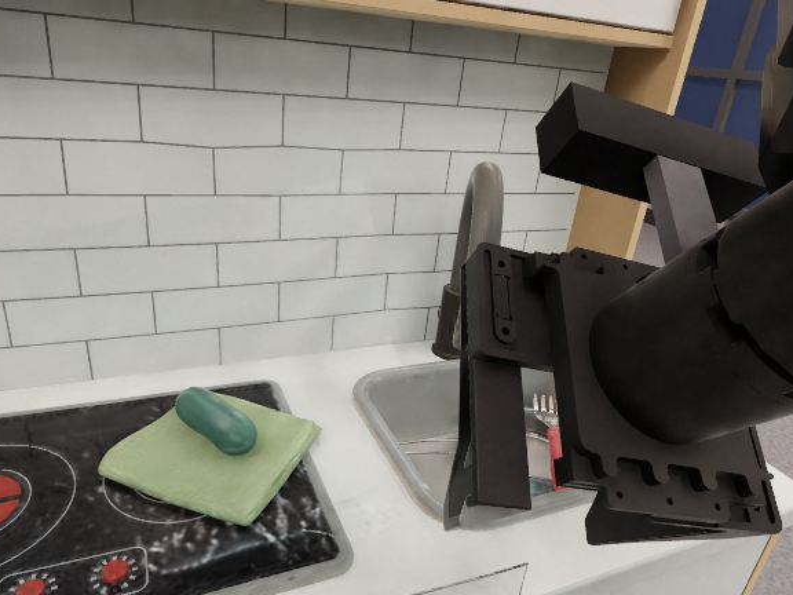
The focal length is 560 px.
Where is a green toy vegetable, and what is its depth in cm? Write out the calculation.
Location: (229, 434)
Endpoints: (205, 436), (229, 403)
Span in pixels = sqrt((229 - 205)^2 + (436 - 403)^2) = 41 px
Actual span ≈ 2.5 cm
Depth = focal length * actual span / span in pixels = 560 * 2.5 / 41 = 34.1 cm
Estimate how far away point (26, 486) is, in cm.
33.0
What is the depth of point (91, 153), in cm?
38.0
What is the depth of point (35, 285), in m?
0.399
